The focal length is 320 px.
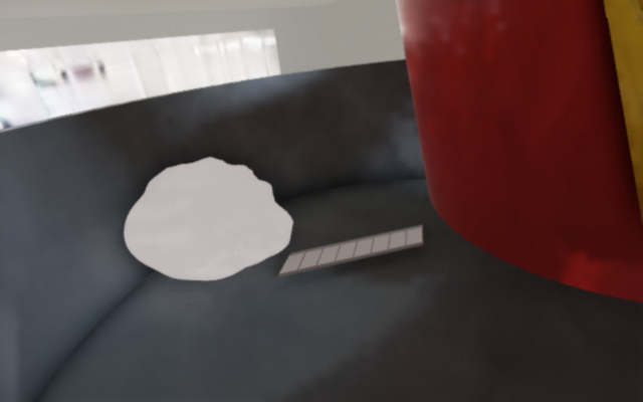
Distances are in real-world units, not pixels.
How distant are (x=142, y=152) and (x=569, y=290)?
0.11 meters

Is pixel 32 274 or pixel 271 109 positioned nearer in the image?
pixel 32 274

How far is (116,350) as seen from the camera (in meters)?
0.07

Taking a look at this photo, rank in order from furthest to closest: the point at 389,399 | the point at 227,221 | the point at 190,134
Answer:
1. the point at 190,134
2. the point at 227,221
3. the point at 389,399

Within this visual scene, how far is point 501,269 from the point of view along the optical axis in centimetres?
7.8

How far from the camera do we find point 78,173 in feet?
0.25

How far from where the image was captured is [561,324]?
0.06 meters

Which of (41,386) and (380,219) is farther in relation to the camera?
(380,219)

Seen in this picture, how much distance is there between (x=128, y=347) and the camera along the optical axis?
6.9cm

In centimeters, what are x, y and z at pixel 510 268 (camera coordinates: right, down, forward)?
(4.6, 1.7, 7.8)

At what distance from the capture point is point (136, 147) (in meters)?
0.09

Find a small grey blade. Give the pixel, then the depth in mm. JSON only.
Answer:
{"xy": [395, 243], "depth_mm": 88}

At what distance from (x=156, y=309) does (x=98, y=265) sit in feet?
0.06

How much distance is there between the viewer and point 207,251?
7.4 centimetres

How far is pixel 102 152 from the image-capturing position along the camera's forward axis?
0.271 feet

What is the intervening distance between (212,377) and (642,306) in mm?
86

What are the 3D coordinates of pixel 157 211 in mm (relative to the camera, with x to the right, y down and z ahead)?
(-43, 3, 84)
